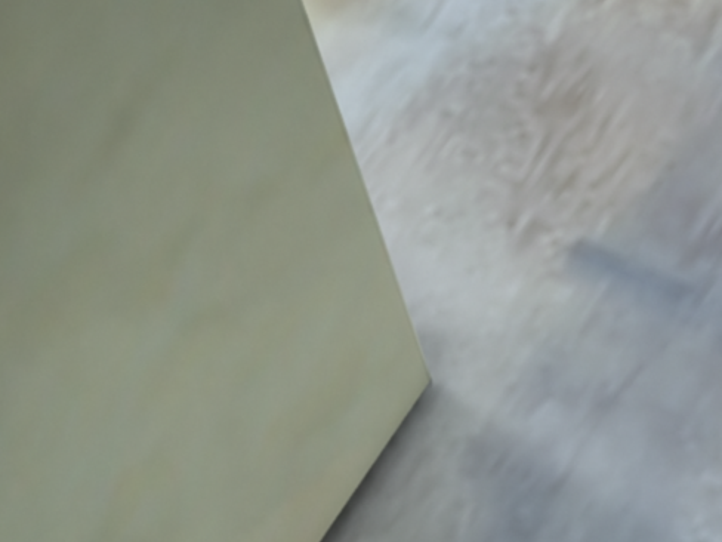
Query: From the camera's viewpoint, is the spot at pixel x=228, y=302 closer in than the spot at pixel x=558, y=264?
Result: yep
Query: From the camera's point of view, is the spot at pixel x=184, y=141 or the spot at pixel x=363, y=336 farther away?
Result: the spot at pixel x=363, y=336
Query: Find the depth of the spot at pixel x=383, y=259. (Unit: centimetres)
Result: approximately 57.6 cm
Query: Guess how far the spot at pixel x=213, y=350 is from the lens. (Unit: centimetres)
Result: approximately 52.5 cm
Query: Where along the depth axis is the spot at pixel x=366, y=279, counting from the camera (centimetres)?
Result: approximately 57.2 cm
